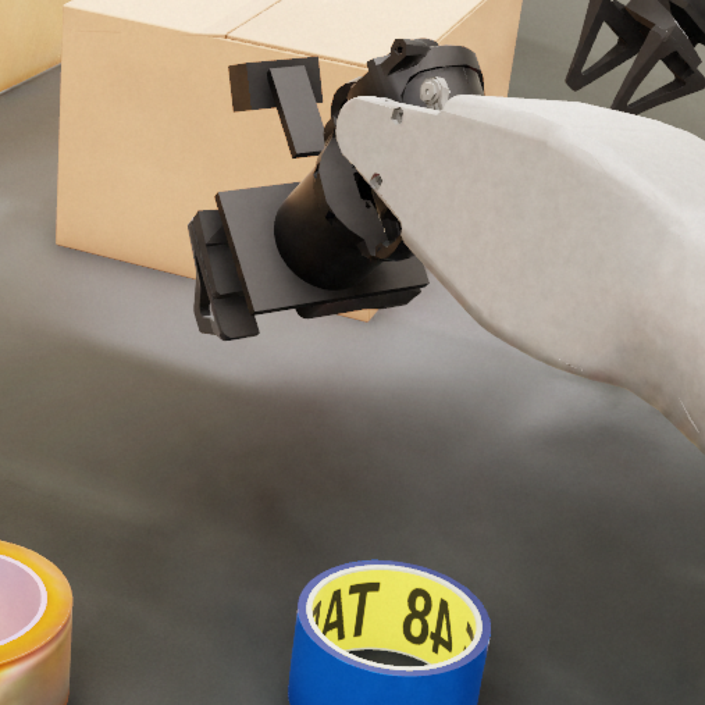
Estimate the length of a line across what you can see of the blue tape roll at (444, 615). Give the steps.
Real span ≈ 8.7 cm
Opposite edges: (292, 649), (482, 672)
Span in pixels = √((482 − 292)² + (672 − 649)²) = 191 px
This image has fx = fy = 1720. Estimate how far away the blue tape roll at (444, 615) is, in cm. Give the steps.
Depth = focal length × real span ÷ span in pixels = 1720 × 8.7 ÷ 191 = 78.3 cm
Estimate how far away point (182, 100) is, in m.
1.140
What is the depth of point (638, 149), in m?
0.664
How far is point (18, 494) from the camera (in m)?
0.933
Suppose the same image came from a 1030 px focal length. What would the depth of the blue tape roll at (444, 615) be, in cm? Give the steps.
Depth = focal length × real span ÷ span in pixels = 1030 × 8.7 ÷ 191 = 46.9 cm
